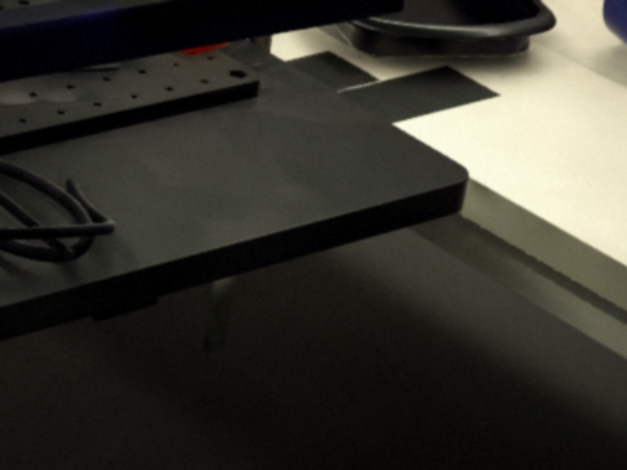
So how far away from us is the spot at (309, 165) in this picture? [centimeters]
127 cm

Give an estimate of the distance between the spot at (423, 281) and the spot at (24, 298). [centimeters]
174 cm

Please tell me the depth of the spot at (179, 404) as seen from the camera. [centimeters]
249 cm

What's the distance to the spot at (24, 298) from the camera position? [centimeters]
109 cm

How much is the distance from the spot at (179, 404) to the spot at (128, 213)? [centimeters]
132 cm

